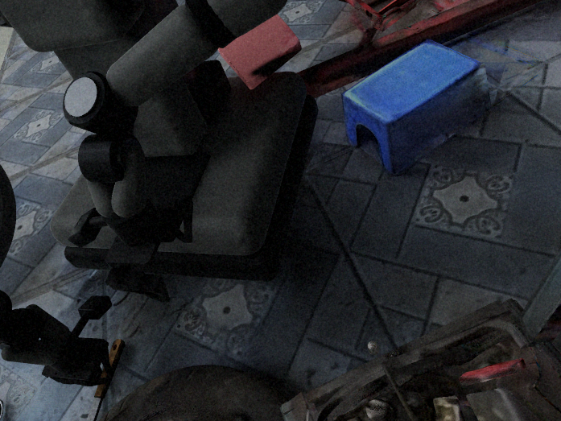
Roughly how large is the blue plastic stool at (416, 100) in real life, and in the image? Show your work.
Actual size: about 31.0 cm
Edges: (355, 143), (475, 59)
Size in pixels = sqrt((475 - 355)^2 + (143 - 59)^2) = 146 px
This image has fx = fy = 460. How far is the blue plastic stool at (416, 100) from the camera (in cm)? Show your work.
Depth = focal length * actual size / size in pixels = 460 * 31.0 / 146 = 97.7 cm
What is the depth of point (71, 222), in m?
0.92
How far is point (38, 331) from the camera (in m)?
0.71
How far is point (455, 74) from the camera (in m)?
0.96
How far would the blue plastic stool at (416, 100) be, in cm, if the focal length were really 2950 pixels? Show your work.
Depth = focal length * actual size / size in pixels = 2950 * 31.0 / 146 = 626.4 cm
